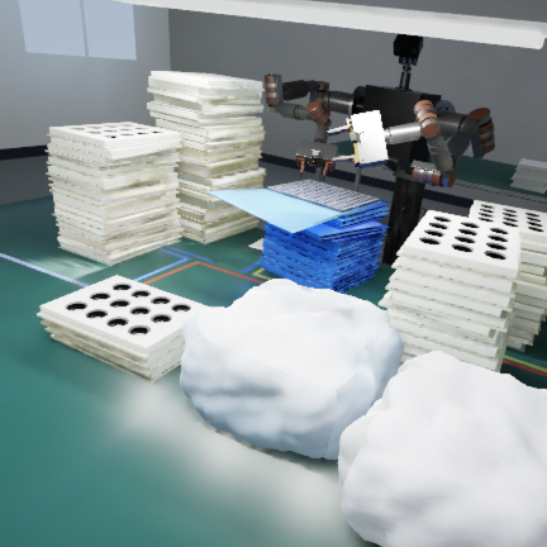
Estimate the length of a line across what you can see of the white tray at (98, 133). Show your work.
Physical size ≈ 35.6 cm
Edge pixels: (65, 139), (177, 132)
Size in the image = √((177 − 65)² + (139 − 132)²) = 112 px
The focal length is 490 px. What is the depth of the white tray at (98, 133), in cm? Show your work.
Distance = focal length × physical size / size in the image = 490 × 35.6 / 112 = 155.8 cm
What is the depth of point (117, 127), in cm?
168.3
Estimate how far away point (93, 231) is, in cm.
161.6
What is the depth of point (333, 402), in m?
0.857
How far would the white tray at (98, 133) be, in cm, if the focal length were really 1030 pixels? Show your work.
Distance = focal length × physical size / size in the image = 1030 × 35.6 / 112 = 327.4 cm
